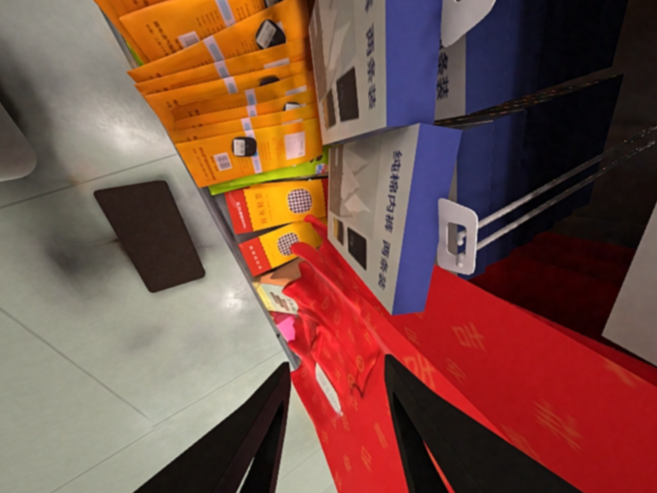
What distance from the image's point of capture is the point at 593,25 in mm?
155

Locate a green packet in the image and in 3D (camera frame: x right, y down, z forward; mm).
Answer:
(321, 165), at (-14, -210, 569)

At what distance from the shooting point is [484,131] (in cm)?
14.4

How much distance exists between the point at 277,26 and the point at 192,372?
1011mm

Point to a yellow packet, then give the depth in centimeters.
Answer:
[286, 209], 58.2 centimeters

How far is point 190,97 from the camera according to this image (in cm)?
36.8

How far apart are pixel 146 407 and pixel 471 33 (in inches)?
46.34

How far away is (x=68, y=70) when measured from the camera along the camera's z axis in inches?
18.70

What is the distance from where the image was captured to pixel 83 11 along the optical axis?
45.7 cm

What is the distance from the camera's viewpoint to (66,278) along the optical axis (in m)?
0.587

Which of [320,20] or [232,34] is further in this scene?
[232,34]

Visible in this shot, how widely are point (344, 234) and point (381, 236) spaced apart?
0.314ft

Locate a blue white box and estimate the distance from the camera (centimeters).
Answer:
(371, 207), 18.9 centimeters

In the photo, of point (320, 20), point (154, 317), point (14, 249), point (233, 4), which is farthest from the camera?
point (154, 317)

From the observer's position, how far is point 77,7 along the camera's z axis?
1.485ft

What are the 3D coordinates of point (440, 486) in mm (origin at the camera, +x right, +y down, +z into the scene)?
(36, 77, 71)

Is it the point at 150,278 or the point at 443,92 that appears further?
the point at 150,278

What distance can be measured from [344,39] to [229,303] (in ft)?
2.613

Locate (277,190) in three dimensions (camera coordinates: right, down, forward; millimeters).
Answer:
(-128, -143, 564)

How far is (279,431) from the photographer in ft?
0.286
